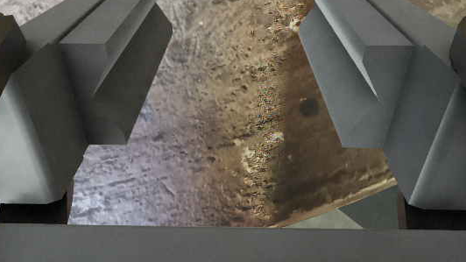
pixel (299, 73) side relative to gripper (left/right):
right
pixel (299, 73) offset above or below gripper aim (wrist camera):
down by 4.7 centimetres
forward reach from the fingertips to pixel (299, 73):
3.9 centimetres
